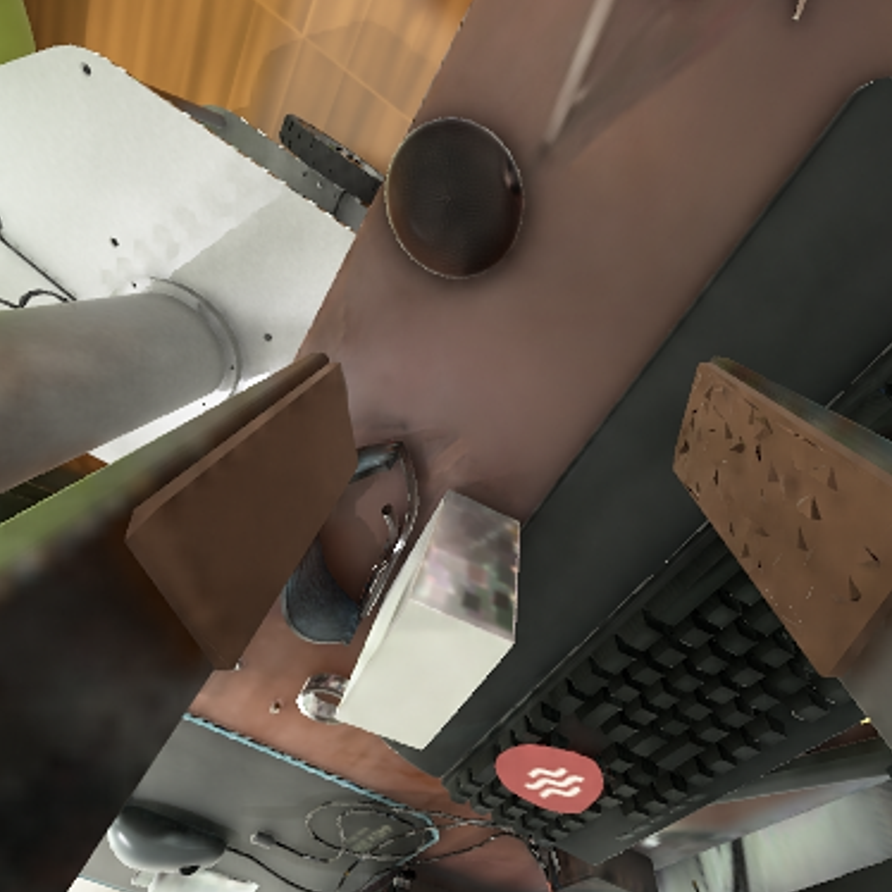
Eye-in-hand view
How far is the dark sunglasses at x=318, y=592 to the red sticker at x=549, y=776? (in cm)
approx 20.2 cm

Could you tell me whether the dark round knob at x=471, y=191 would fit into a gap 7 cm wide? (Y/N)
Y.

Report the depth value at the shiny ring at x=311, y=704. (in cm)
30.6 cm.

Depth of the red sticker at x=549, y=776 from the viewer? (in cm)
26.9 cm.

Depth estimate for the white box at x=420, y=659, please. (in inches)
6.4 in from the camera.

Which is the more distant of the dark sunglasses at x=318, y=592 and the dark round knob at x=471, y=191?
The dark sunglasses, by depth.

